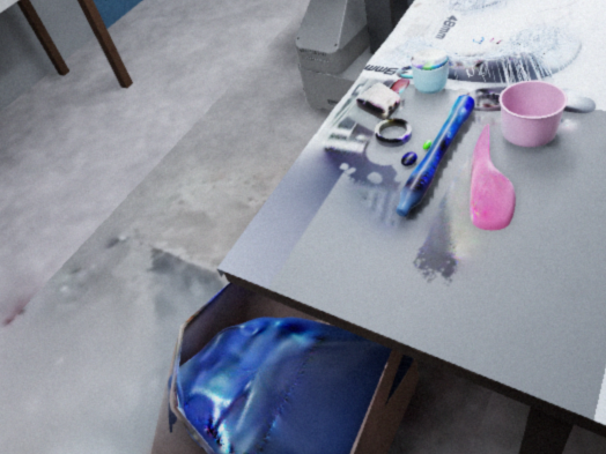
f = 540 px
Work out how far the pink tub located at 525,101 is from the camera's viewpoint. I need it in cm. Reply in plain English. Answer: Somewhere near 104cm.
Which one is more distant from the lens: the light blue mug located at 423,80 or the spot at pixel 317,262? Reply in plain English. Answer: It's the light blue mug located at 423,80.
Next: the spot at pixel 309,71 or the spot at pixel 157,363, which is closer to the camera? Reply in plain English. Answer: I'd say the spot at pixel 157,363.
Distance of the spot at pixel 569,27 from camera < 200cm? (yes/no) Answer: Yes
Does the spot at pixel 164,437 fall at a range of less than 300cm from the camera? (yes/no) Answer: Yes
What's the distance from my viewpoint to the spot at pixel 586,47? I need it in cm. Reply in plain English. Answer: The spot at pixel 586,47 sits about 117cm away.
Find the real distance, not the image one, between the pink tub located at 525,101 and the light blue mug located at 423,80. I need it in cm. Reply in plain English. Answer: 20cm or so.
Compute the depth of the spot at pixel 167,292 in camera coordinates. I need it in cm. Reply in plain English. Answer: It's roughly 189cm from the lens.
